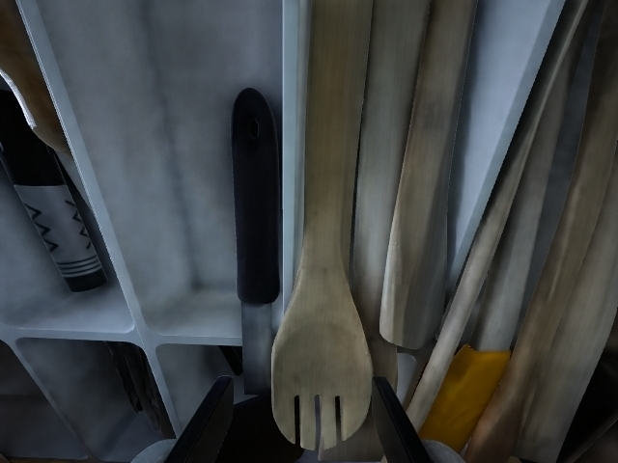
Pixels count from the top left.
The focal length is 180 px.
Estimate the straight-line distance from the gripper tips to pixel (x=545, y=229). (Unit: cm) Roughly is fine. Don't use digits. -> Nineteen centimetres
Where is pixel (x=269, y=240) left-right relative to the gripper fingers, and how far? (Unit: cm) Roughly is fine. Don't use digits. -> Left two centimetres
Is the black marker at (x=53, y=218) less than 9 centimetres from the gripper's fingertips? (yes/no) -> No
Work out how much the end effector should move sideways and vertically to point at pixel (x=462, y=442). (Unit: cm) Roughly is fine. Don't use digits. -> Right eleven centimetres and down six centimetres
